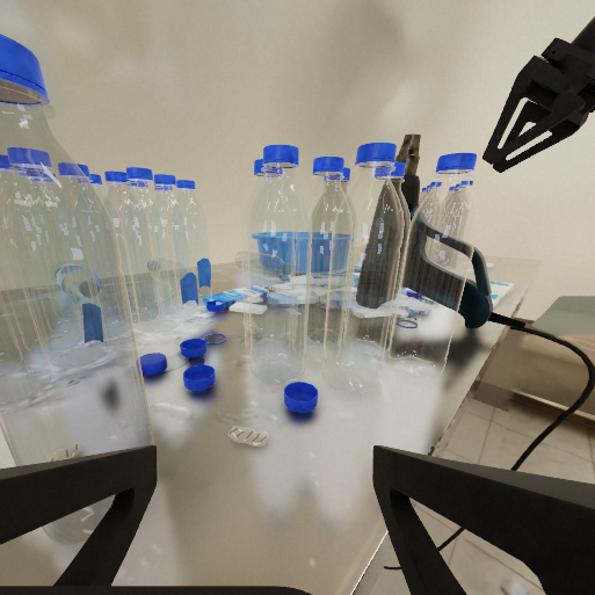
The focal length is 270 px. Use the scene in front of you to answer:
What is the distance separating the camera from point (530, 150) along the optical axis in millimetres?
391

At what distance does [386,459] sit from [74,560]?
8.5cm

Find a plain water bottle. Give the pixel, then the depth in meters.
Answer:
(155,266), 0.333 meters

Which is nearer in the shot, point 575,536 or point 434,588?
point 575,536

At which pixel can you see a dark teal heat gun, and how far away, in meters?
[477, 291], 0.401 meters

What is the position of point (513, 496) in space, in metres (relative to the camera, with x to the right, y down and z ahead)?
(0.031, 0.029, 0.041)

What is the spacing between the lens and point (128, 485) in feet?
0.230

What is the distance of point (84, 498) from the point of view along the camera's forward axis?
0.055m

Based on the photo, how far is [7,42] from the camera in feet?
0.270

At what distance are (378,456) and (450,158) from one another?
9.59 inches

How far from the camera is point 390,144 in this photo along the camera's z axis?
206 millimetres

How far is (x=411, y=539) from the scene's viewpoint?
69 mm

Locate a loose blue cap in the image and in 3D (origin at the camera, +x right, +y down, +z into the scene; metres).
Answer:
(306, 396), at (0.006, 0.089, 0.241)

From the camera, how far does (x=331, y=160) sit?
0.252 metres

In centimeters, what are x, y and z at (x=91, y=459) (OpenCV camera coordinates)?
(-4.8, 3.8, 5.8)

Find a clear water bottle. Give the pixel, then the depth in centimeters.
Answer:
[44, 320], 8.8 centimeters

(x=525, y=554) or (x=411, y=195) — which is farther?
(x=411, y=195)

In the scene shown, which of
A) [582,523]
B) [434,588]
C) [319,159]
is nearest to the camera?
[582,523]

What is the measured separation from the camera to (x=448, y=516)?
0.176 ft

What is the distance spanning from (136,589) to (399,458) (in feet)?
0.234

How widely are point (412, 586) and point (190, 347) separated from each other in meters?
0.301
